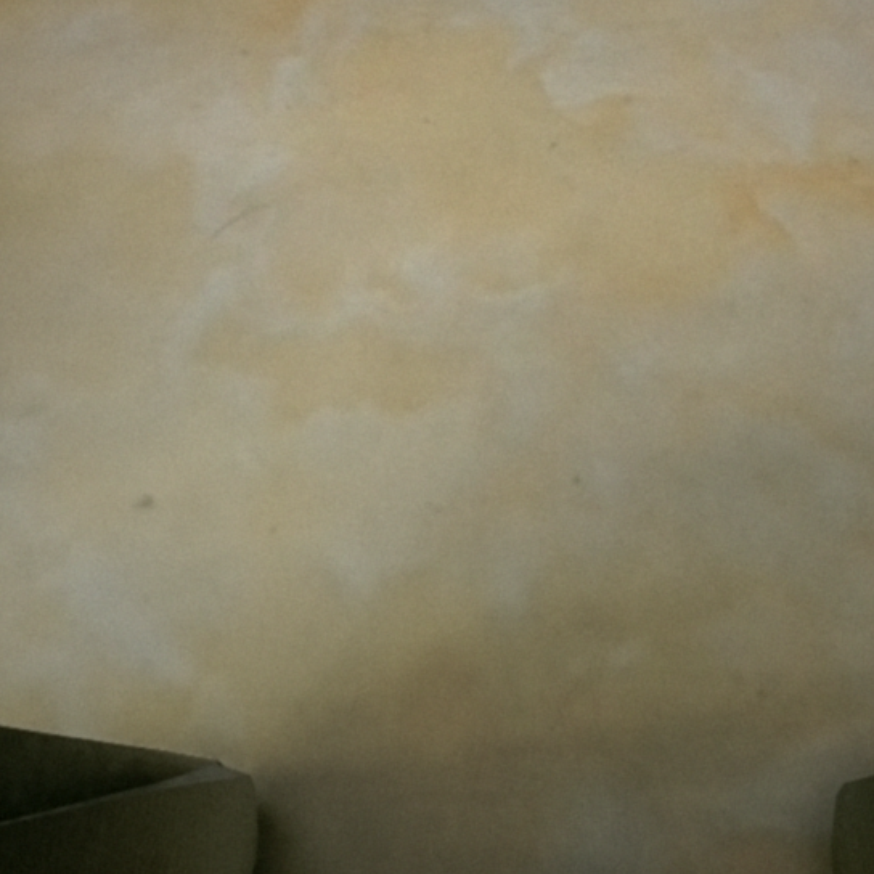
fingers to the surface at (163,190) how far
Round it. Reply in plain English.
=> From the end effector fingertips to the surface at (163,190) it is 11 cm.
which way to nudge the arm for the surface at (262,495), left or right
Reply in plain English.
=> From the hand's current position, the surface at (262,495) is to the left.
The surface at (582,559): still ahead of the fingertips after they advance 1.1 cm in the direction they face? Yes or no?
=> yes
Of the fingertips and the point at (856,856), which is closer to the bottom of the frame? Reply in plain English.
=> The point at (856,856) is nearer the bottom of the frame than the fingertips.
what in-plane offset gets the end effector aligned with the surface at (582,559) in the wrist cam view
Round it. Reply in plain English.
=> To line the gripper up with the surface at (582,559), it should move 1 cm to the right and 1 cm up.
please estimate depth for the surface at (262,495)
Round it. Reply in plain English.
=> The surface at (262,495) sits 12 cm from the camera.
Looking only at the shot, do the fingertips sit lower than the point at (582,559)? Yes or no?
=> Yes.
